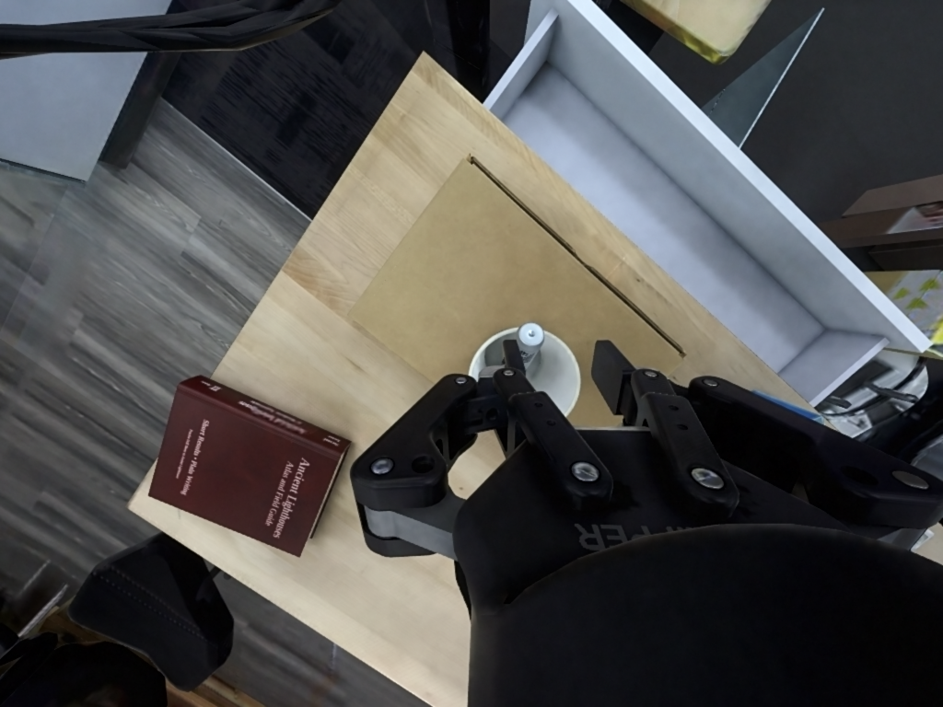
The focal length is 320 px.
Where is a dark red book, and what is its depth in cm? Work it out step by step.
Location: (240, 442)
Edge pixels: (164, 431), (328, 498)
Span in the image = √((328 - 164)² + (498 - 431)²) = 177 px
Actual span ≈ 24.9 cm
Distance from the camera = focal length · actual span / span in the image = 320 · 24.9 / 177 = 45.0 cm
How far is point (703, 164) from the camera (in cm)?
46.6
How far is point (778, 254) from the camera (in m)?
0.510
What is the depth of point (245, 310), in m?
1.348
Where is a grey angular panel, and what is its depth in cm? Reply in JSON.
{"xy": [755, 88], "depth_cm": 71.9}
